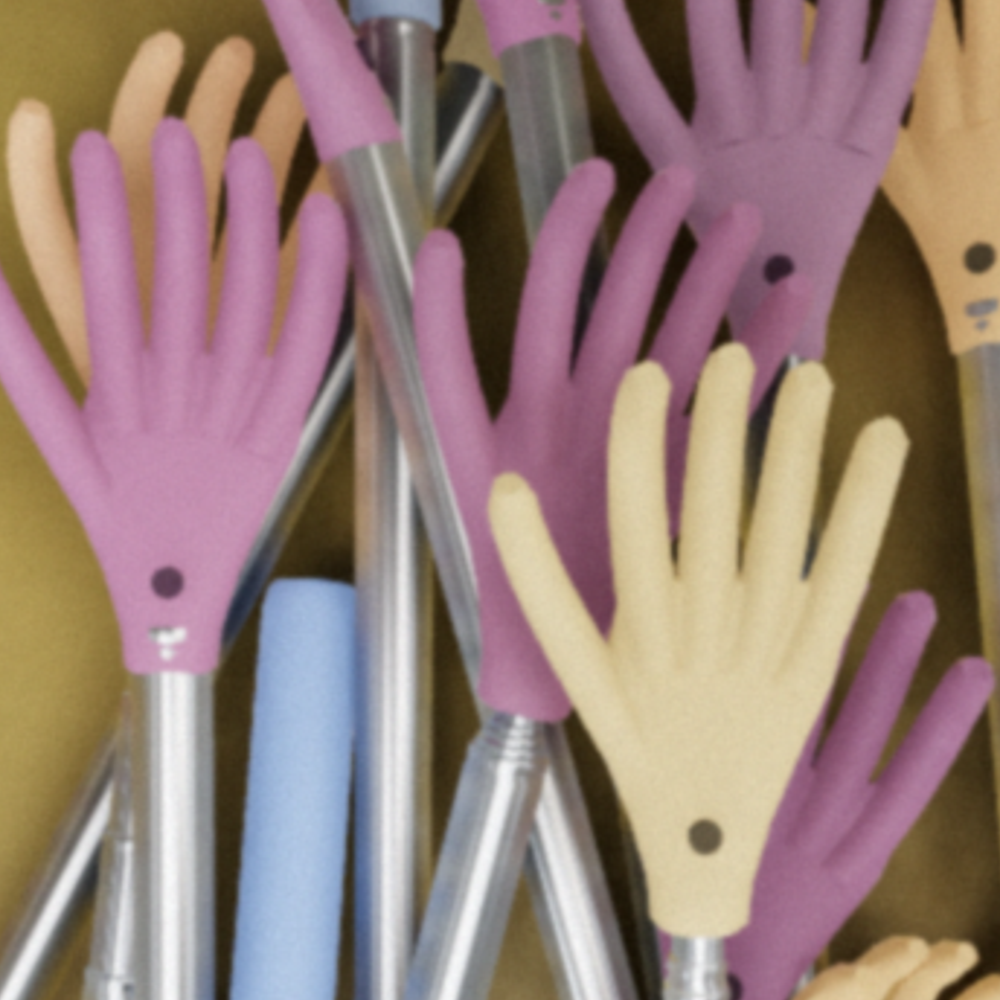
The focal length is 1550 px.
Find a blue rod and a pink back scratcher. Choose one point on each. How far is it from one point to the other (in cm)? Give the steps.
Blue rod: at (312, 797), depth ~ 19.3 cm
Pink back scratcher: at (155, 521), depth ~ 18.1 cm
Gap across the image ~ 3.7 cm
Depth gap = 19.3 - 18.1 = 1.2 cm
Distance = sqrt(gap across the image**2 + depth gap**2) = sqrt(3.7**2 + 1.2**2) = 3.9 cm
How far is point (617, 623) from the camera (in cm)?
17.0
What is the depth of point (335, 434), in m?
0.200
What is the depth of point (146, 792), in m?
0.182
